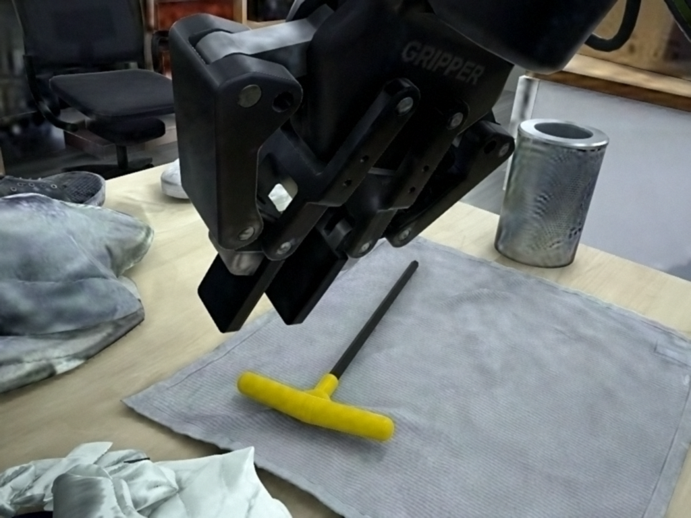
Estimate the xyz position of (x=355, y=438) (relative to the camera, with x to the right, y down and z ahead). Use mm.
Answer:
(8, 133, 466)

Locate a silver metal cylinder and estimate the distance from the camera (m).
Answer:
(530,237), 0.722 m

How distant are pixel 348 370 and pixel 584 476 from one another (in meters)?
0.197

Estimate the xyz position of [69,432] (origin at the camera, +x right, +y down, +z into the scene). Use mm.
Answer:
(-197, 124, 451)

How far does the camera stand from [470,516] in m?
0.411

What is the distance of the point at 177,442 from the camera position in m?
0.451

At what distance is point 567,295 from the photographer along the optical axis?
67.9 cm

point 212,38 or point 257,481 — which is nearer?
point 212,38

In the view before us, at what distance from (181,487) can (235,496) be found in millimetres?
42

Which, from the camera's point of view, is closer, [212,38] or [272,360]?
[212,38]

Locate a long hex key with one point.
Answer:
[355, 419]

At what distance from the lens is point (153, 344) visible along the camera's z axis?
1.796ft

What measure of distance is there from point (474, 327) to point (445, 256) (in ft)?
0.477

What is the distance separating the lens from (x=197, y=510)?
0.333 metres

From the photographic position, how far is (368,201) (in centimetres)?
21.1

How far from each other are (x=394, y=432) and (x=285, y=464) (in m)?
0.090

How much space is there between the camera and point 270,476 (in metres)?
0.431

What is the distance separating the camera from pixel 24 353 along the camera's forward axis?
48.6cm

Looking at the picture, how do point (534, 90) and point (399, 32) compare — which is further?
point (534, 90)
